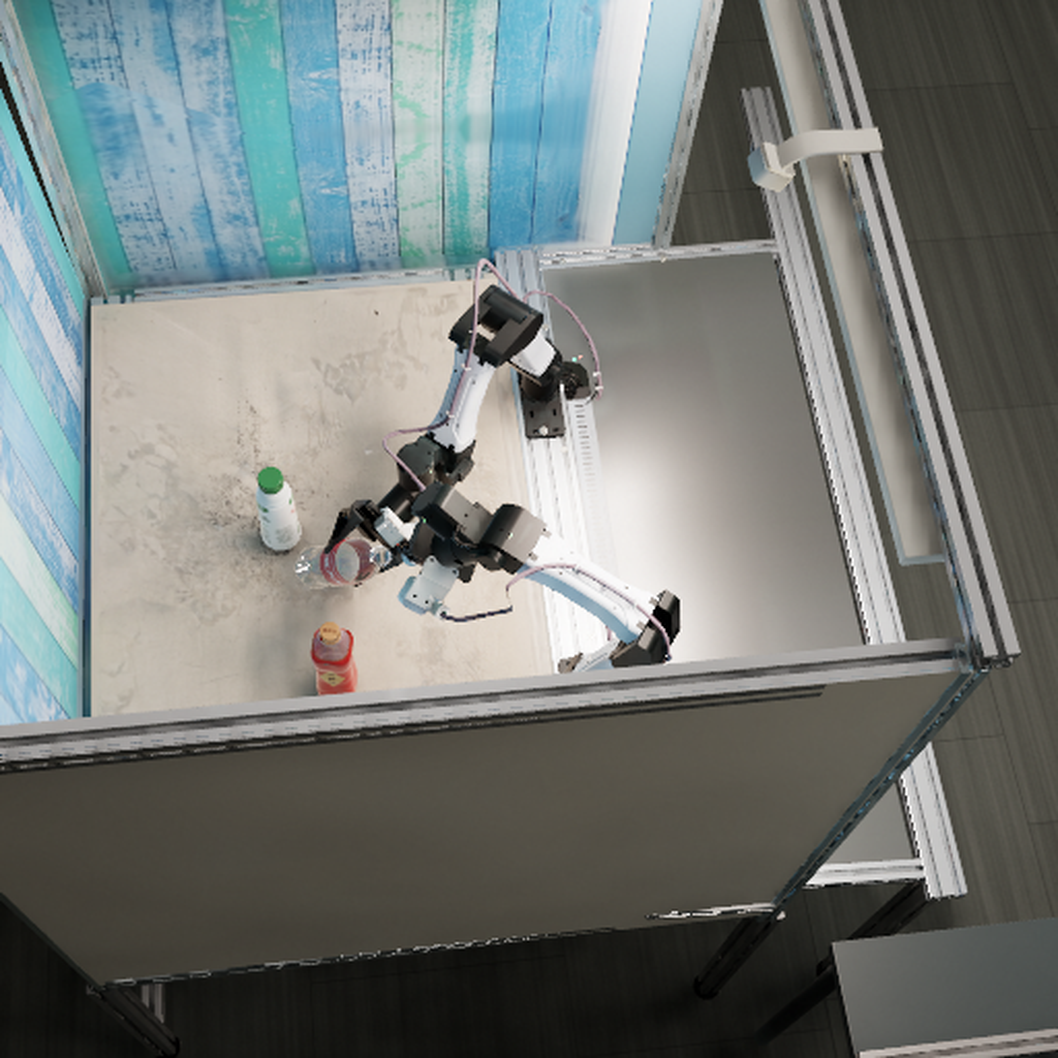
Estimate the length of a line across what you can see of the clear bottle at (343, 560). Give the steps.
Actual size ≈ 6.6 cm
Endpoints: (341, 541), (346, 584)
Size in pixels = √((346 - 341)² + (584 - 541)²) = 43 px
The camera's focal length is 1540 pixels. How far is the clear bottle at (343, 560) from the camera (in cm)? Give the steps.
Depth = focal length · actual size / size in pixels = 1540 · 6.6 / 43 = 236.4 cm
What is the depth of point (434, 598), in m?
2.142
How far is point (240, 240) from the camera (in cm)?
273.6
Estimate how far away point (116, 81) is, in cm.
235.9
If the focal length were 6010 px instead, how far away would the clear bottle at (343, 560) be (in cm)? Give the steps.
Depth = focal length · actual size / size in pixels = 6010 · 6.6 / 43 = 922.5 cm
